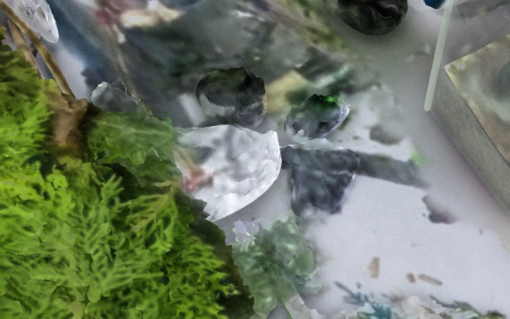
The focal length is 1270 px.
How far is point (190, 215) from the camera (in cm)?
60.2
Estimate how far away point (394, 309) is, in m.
0.62
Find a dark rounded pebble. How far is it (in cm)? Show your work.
Location: (243, 90)
Opposite edges: (196, 89), (266, 101)
Size in the image = √((266 - 196)² + (101 - 89)²) = 71 px
Real size ≈ 3.9 cm
Distance from the camera = focal length × real size / size in the image = 1270 × 3.9 / 71 = 69.8 cm
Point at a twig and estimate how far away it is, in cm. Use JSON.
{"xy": [55, 68], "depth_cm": 69.1}
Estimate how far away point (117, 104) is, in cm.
67.5
